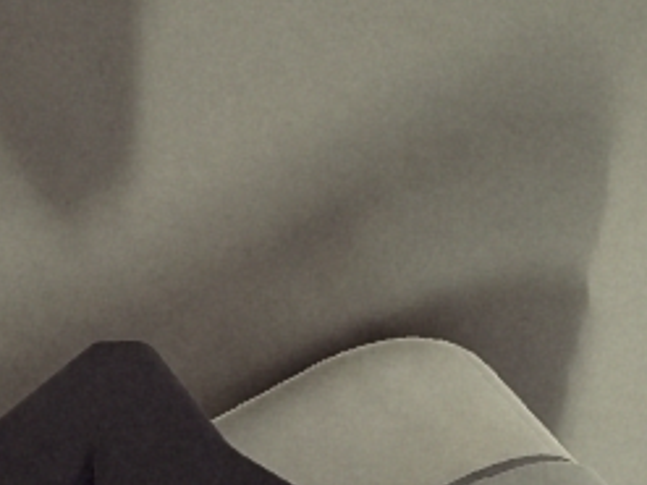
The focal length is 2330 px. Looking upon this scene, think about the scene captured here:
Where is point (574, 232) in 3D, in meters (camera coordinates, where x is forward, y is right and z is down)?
(0.211, 0.023, -0.001)

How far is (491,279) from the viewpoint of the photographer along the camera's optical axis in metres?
0.21

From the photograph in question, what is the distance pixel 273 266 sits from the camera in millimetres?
185

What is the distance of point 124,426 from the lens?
0.13 metres

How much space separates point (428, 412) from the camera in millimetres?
193

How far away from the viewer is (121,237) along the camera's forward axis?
0.17 metres

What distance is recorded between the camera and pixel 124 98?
158 mm

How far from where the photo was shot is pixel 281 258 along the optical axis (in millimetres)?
185

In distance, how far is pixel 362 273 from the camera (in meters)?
0.19

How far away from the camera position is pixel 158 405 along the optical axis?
0.14 m

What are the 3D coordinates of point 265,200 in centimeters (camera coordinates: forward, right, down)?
(17.7, -0.4, -0.3)

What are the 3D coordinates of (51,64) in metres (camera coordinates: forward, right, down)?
(0.151, -0.018, -0.012)
